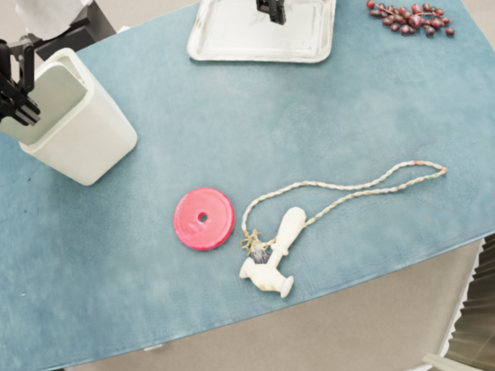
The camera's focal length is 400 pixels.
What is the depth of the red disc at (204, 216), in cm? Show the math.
True span ≈ 9.6 cm
Edge pixels: (204, 187), (204, 250)
Span in pixels = 250 - 187 = 63 px
Depth = focal length * true span / span in pixels = 400 * 9.6 / 63 = 61.0 cm
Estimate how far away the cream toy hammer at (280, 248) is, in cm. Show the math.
True span ≈ 12.5 cm
Edge pixels: (260, 289), (300, 209)
Span in pixels = sqrt((300 - 260)^2 + (289 - 209)^2) = 89 px
Depth = focal length * true span / span in pixels = 400 * 12.5 / 89 = 56.2 cm
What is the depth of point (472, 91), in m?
0.641
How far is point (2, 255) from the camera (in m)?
0.604
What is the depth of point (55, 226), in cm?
61.4
